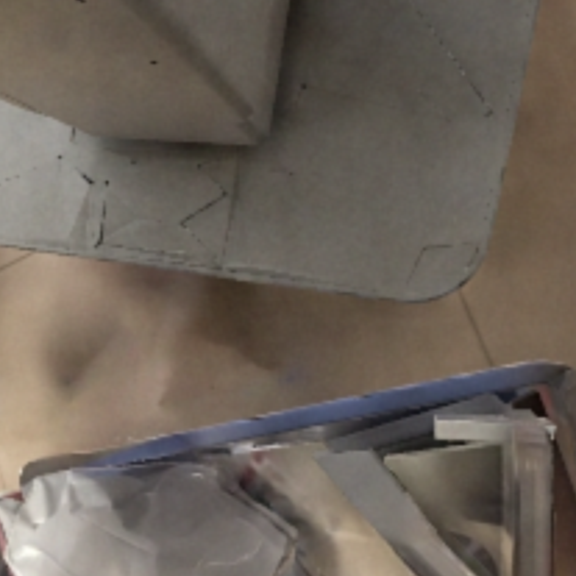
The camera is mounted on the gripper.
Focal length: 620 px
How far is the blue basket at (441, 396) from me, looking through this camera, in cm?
45.2
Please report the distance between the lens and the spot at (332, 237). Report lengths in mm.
505
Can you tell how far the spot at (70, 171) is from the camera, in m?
0.538
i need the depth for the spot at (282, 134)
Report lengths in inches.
20.1
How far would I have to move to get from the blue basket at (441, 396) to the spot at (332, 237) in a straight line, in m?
0.141
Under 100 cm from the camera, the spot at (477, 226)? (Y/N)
Y
